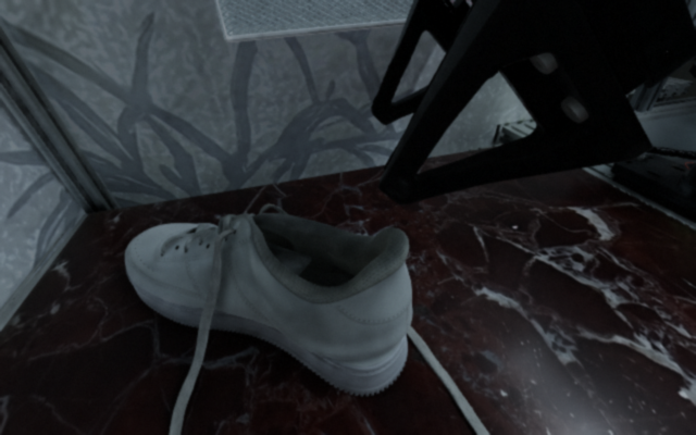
the white shoe at 343,291 depth:
0.16 m
the white mesh basket at 303,29 distance to camera:
0.31 m
the spot at 302,405/the spot at 443,202 closer to camera:
the spot at 302,405
